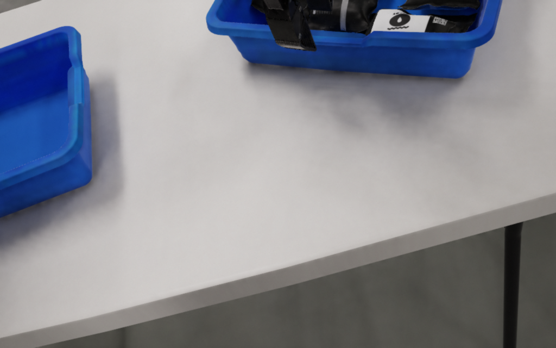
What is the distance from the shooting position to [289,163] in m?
0.575

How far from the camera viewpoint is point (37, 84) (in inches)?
28.60

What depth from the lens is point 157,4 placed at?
32.13 inches

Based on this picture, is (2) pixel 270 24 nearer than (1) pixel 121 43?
Yes

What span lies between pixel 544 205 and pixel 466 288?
78.3 cm

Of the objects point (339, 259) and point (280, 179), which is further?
point (280, 179)

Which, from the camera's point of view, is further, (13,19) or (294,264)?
(13,19)

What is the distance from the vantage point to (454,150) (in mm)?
535

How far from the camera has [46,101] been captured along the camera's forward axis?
735 millimetres

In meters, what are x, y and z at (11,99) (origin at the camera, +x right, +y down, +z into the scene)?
(-0.363, -0.101, 0.734)

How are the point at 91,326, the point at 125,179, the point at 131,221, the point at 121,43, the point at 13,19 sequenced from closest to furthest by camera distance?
the point at 91,326
the point at 131,221
the point at 125,179
the point at 121,43
the point at 13,19

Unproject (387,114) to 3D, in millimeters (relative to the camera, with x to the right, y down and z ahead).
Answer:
(118, -64, 583)

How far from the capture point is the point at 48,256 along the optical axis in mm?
578

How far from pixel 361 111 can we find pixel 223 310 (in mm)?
874

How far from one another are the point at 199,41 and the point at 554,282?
939 millimetres

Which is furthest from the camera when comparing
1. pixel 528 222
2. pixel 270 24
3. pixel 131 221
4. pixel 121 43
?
pixel 528 222

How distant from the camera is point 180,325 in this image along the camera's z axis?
1338mm

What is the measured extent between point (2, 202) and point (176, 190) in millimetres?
193

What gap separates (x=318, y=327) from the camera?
1252 mm

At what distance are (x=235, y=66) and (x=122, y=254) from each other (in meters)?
0.277

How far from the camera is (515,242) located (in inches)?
33.45

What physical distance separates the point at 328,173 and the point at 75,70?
33.2 cm

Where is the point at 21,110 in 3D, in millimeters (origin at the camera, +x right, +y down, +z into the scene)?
(-350, -86, 737)
